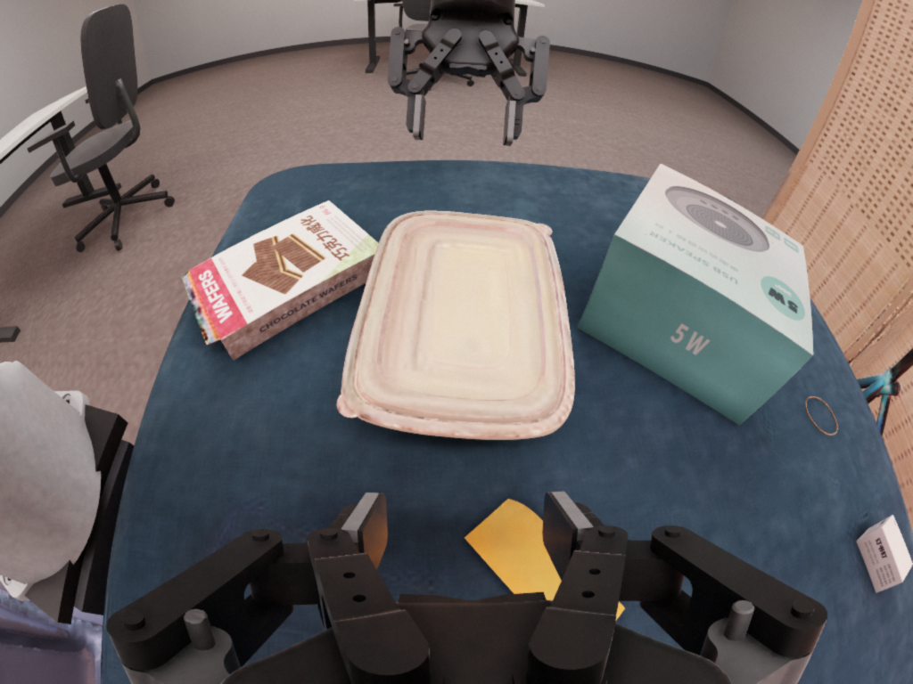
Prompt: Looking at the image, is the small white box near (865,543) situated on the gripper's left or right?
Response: Right, that's it.

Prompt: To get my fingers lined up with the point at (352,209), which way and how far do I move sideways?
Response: 11.3 cm to the left to line up with the point at (352,209).

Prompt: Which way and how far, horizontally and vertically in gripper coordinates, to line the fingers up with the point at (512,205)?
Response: The in-plane displacement from the gripper axis to the point at (512,205) amounts to 5.7 cm to the right and 22.3 cm up.

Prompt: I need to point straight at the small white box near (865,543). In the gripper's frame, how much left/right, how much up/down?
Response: In the gripper's own frame, pointing the fingers straight at the small white box near (865,543) calls for a shift of 34.3 cm to the right and 10.4 cm down.

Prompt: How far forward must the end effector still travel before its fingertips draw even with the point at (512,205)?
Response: I'd say 27.4 cm.

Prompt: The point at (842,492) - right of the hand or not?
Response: yes

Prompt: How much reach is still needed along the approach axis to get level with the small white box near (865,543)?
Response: The small white box near (865,543) is 4.5 cm ahead.

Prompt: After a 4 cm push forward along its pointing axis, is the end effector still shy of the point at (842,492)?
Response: yes

